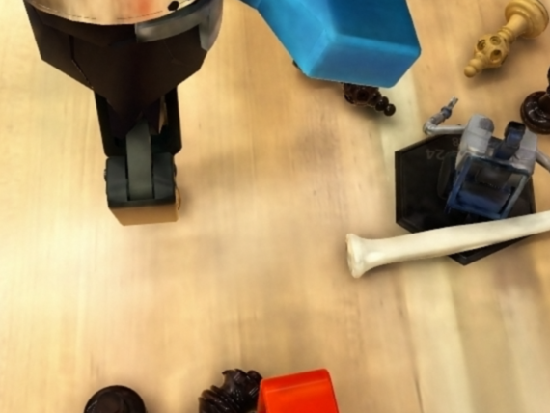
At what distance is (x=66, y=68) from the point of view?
31.5cm

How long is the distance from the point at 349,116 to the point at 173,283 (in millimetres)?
151

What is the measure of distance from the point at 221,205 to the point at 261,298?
0.198ft

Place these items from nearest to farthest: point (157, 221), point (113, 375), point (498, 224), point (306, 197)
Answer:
point (157, 221), point (113, 375), point (498, 224), point (306, 197)

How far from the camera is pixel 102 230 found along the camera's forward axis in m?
0.451

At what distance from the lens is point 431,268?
0.455 m

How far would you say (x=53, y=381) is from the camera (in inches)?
16.21

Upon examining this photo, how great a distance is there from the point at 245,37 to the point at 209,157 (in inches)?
3.63

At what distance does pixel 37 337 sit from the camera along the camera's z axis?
421 mm

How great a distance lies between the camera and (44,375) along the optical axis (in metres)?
0.413

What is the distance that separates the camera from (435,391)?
424mm

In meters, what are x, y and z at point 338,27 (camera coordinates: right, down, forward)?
(0.021, -0.058, 0.265)

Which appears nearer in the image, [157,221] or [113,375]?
[157,221]

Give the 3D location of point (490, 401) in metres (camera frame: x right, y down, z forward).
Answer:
(0.112, 0.101, 0.423)

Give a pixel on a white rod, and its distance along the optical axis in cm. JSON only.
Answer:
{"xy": [440, 242], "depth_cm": 43.9}

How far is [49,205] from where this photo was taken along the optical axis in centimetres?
45.6

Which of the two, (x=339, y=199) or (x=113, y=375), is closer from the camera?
(x=113, y=375)

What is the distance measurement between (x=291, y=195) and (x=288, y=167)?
1.9 centimetres
